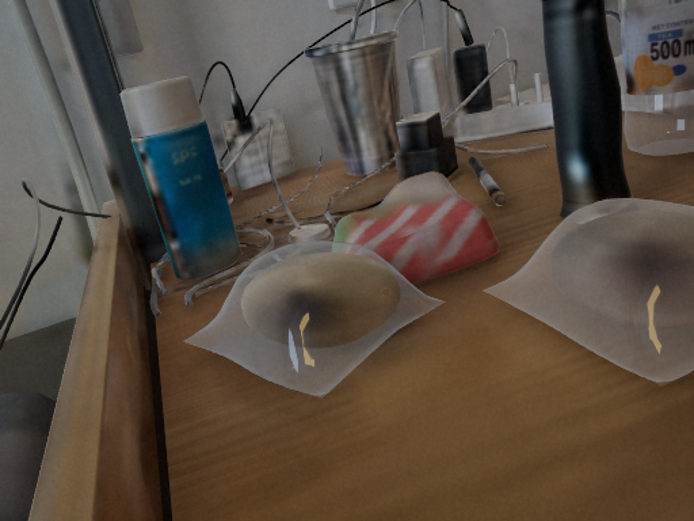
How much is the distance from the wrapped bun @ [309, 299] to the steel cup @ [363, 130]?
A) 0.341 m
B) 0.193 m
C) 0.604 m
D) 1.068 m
A
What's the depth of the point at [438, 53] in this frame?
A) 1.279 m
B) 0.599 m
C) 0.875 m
B
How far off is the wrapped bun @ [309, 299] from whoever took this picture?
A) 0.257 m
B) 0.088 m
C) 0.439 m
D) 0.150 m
A
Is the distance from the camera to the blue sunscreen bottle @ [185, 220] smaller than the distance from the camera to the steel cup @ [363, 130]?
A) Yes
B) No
A
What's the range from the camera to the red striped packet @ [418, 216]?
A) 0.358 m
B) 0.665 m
A
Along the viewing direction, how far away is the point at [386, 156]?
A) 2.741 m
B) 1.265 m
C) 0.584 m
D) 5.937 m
C
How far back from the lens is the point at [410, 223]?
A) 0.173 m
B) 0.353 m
B
